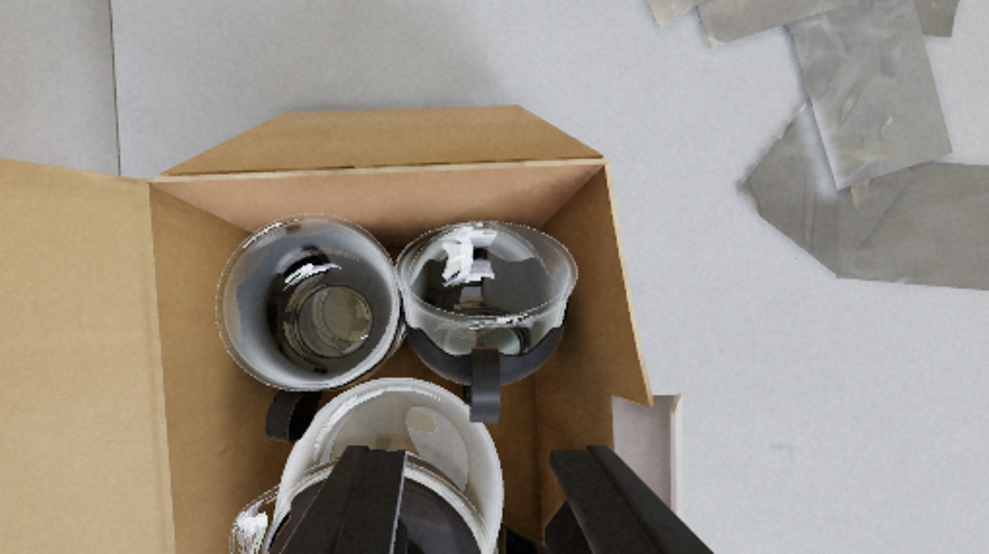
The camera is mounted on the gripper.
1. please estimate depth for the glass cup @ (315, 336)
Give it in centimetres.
Roughly 20.4 cm from the viewpoint.
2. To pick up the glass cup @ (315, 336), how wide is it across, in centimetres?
About 7.7 cm, judging by the image.
